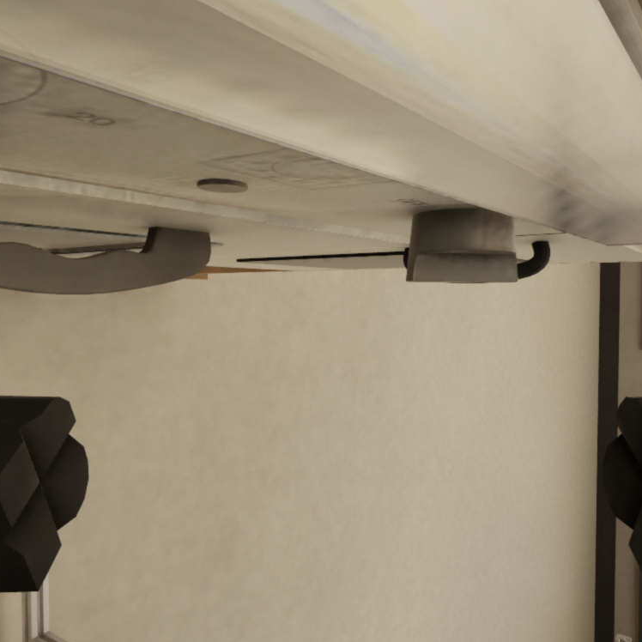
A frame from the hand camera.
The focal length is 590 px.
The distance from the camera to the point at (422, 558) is one thousand five hundred forty-six millimetres.
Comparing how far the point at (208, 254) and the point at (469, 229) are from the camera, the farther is the point at (208, 254).
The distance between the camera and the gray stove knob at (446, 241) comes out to two hundred one millimetres.
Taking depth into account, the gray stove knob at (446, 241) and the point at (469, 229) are nine millimetres apart.
